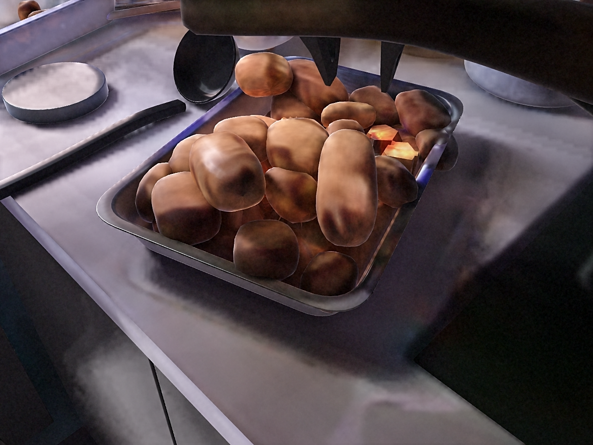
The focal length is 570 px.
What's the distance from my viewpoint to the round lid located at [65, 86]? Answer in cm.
That's 51.7cm.
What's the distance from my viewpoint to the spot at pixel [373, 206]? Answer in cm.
That's 32.8cm.
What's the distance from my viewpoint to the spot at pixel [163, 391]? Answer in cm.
That's 47.1cm.
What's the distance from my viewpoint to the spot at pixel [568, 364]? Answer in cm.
That's 31.1cm.
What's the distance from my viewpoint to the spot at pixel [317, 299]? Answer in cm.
That's 30.5cm.
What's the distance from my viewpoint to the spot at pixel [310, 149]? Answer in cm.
That's 35.9cm.
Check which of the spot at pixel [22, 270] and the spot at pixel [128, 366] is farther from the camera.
The spot at pixel [22, 270] is more distant.
